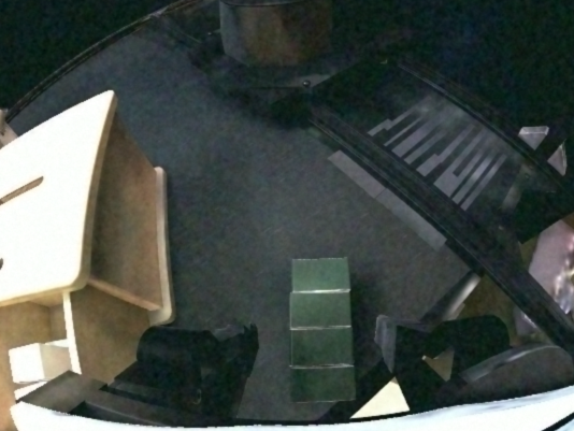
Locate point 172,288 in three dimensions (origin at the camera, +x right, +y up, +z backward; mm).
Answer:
(-90, -57, -207)

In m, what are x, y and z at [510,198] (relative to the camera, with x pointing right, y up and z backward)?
(0.224, 0.016, -0.225)

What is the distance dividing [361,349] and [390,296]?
0.046 m

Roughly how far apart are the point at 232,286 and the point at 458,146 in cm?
26.5

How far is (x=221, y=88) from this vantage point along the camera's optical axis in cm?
27.1

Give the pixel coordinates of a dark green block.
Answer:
(330, 348)

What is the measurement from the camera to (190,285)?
21.1 centimetres

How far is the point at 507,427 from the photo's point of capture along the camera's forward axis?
0.088 feet

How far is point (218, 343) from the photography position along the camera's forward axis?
0.292 feet

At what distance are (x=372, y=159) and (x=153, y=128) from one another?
0.819ft

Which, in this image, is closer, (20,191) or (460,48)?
(20,191)

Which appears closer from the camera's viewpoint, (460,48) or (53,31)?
(460,48)

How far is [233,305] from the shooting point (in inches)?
7.96

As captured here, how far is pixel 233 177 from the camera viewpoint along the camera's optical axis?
25.8 centimetres

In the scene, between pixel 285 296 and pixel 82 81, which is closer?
pixel 285 296

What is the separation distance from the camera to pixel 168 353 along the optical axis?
71mm

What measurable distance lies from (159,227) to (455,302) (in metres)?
0.249

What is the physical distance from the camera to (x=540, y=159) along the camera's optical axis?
0.233 metres
